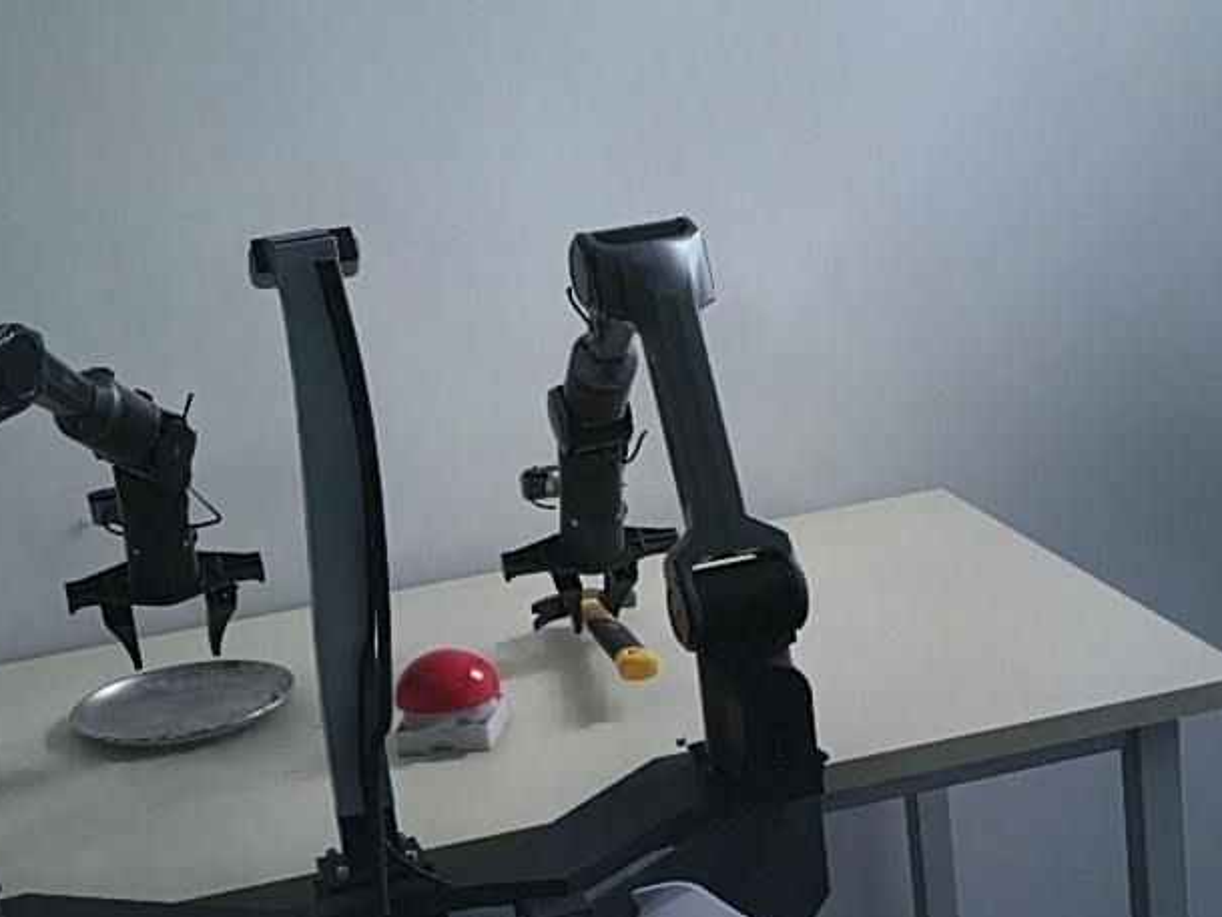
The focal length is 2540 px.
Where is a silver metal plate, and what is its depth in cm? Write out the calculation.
Location: (255, 689)
Edge pixels: (68, 722), (296, 683)
Apparent span = sqrt((296 - 68)^2 + (722 - 683)^2) = 231 px
Real span ≈ 20.3 cm
Depth = focal length * real span / apparent span = 2540 * 20.3 / 231 = 223.2 cm
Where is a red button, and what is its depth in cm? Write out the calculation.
Location: (468, 715)
Edge pixels: (444, 648), (452, 750)
Apparent span = sqrt((452 - 444)^2 + (750 - 648)^2) = 102 px
Real span ≈ 8.7 cm
Depth = focal length * real span / apparent span = 2540 * 8.7 / 102 = 216.6 cm
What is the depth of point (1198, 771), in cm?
295.1
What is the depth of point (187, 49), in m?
2.397
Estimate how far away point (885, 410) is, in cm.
271.0
